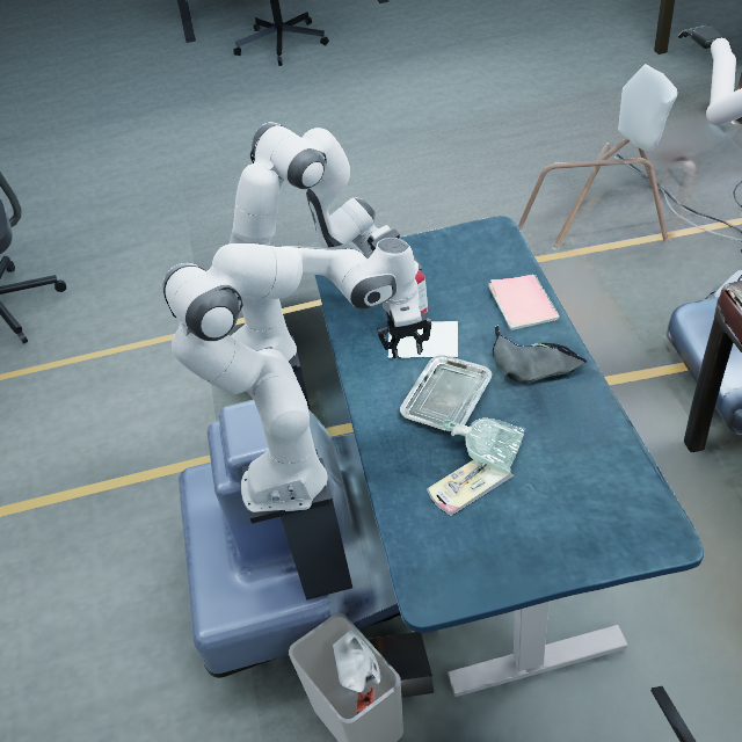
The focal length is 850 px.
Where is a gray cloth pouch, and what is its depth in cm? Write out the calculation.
Location: (523, 357)
Endpoints: (492, 349), (571, 373)
Apparent size = sqrt((571 - 492)**2 + (373 - 349)**2) = 83 px
True size ~ 23.0 cm
Depth = focal length * true size / apparent size = 850 * 23.0 / 83 = 235.5 cm
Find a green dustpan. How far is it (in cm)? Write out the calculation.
Location: (506, 438)
Endpoints: (443, 425), (518, 450)
Apparent size = sqrt((518 - 443)**2 + (450 - 425)**2) = 79 px
True size ~ 20.4 cm
Depth = focal length * true size / apparent size = 850 * 20.4 / 79 = 219.5 cm
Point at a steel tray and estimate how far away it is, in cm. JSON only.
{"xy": [443, 373], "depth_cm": 244.6}
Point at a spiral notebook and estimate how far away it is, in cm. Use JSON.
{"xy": [523, 297], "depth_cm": 262.1}
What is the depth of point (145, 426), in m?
3.462
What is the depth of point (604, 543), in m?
2.011
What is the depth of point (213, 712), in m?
2.600
